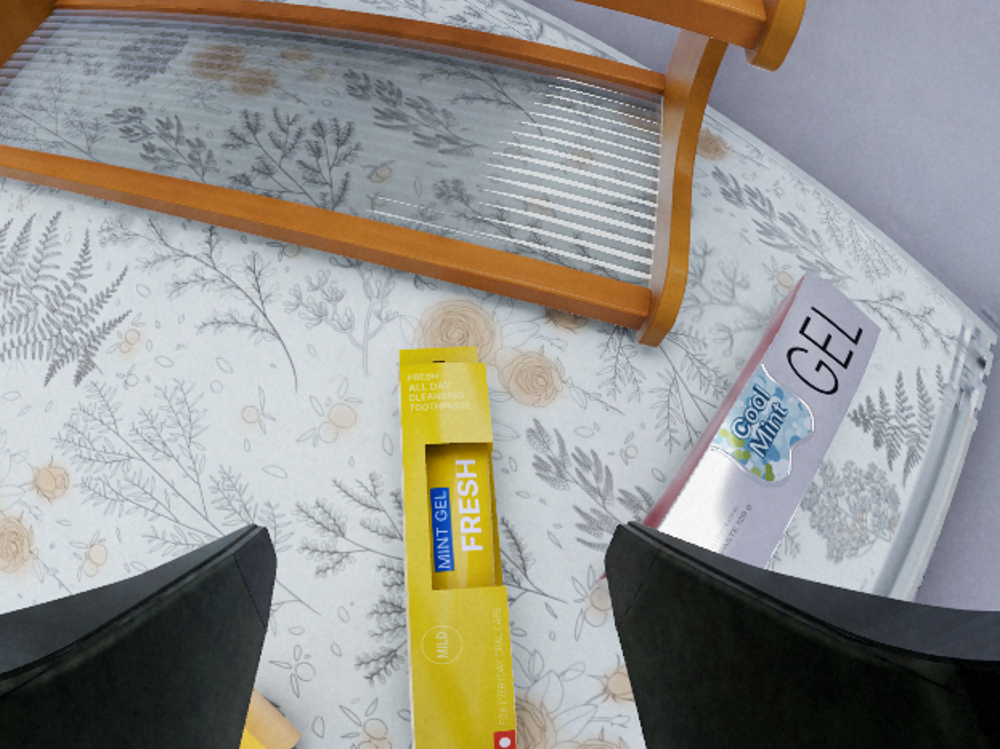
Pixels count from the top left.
Q1. How far is the brown wooden shelf at pixel x=238, y=101 from where the fingertips are?
[1] 6.6 in
[2] 12.5 in
[3] 3.5 in
A1. 2

Q2. how far do the fingers have to go forward to get to the yellow toothpaste box at pixel x=451, y=507
[1] 2.0 in
[2] 3.4 in
A2. 2

Q3. Is the gap between the fingertips and pixel x=111, y=446 smaller than 4 in?
[1] No
[2] Yes
A3. 1

